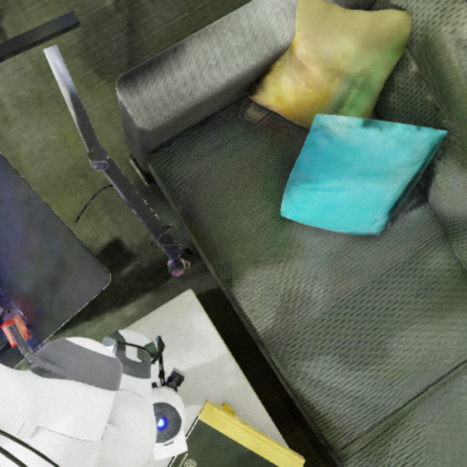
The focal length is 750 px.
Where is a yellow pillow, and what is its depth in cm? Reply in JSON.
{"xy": [328, 58], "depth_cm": 154.8}
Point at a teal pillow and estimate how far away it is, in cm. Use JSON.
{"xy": [352, 170], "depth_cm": 155.0}
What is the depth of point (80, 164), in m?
2.10
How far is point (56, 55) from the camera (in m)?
1.27
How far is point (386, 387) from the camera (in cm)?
176.5
